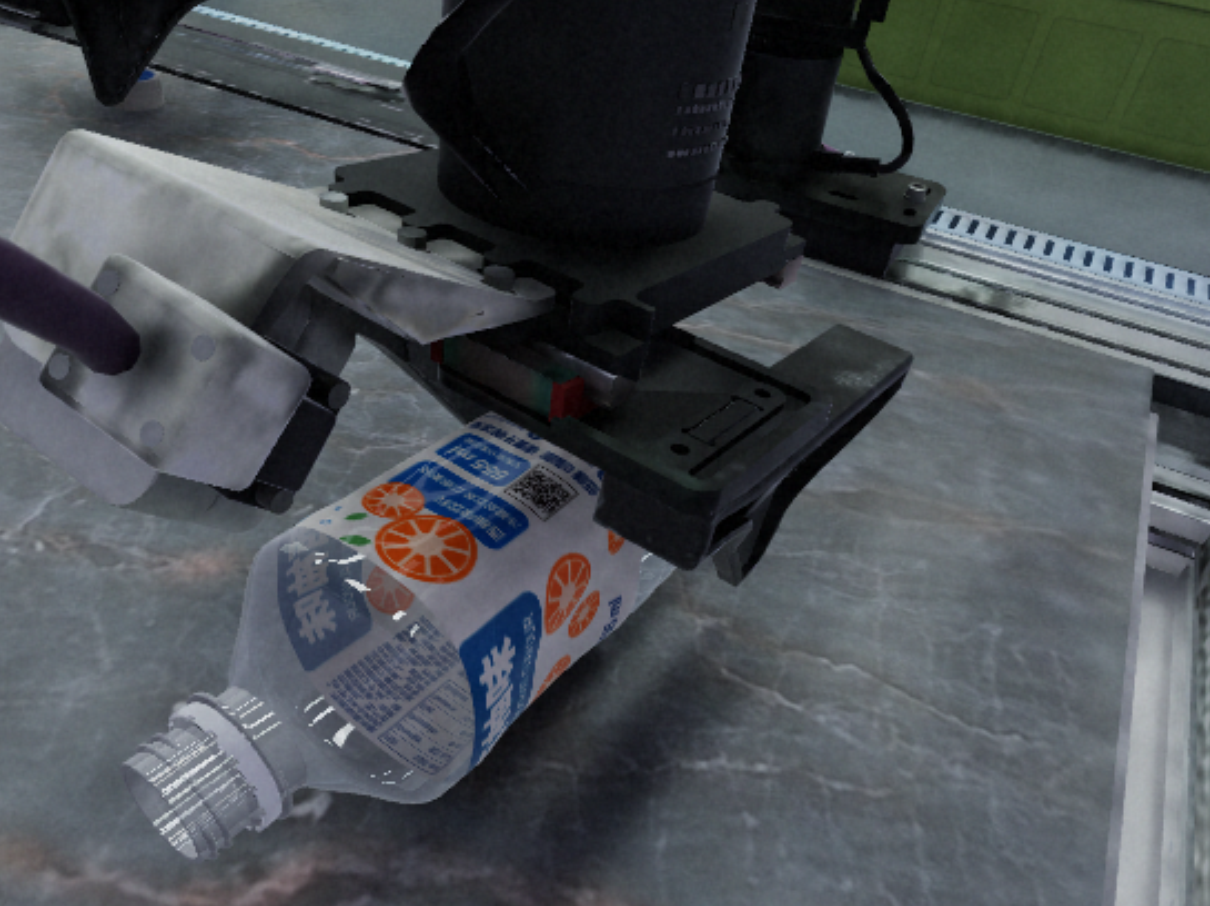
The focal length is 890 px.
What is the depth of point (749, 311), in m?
0.426
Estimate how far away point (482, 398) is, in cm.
15.8
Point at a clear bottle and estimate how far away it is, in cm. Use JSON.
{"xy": [378, 640], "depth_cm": 17.7}
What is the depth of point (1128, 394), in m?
0.403
